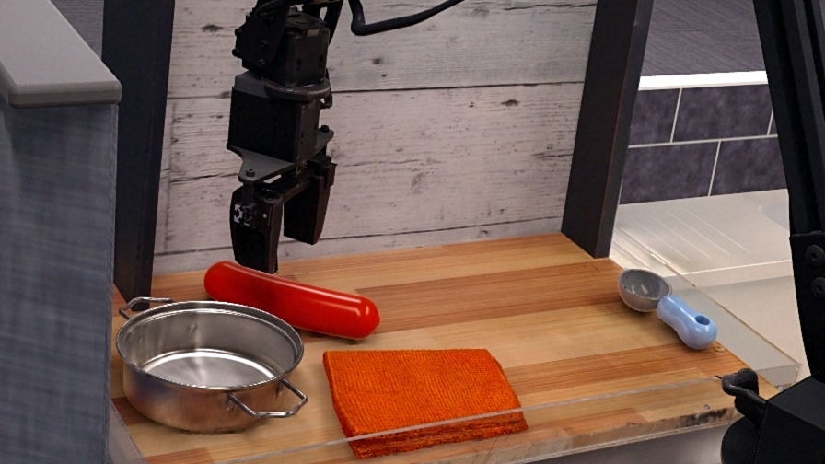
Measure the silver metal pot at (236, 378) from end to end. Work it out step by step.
Physical size ≈ 8.9 cm
Edges: (123, 361), (292, 371)
Size in pixels = √((292 - 123)² + (371 - 361)²) = 169 px
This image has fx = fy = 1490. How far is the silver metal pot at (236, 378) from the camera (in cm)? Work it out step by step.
Distance = focal length · physical size / size in pixels = 1490 · 8.9 / 169 = 78.5 cm
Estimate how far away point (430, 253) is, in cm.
104.0
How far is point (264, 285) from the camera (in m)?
0.907
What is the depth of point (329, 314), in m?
0.894
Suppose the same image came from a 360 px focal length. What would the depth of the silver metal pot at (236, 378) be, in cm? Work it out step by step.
Distance = focal length · physical size / size in pixels = 360 · 8.9 / 169 = 19.0 cm
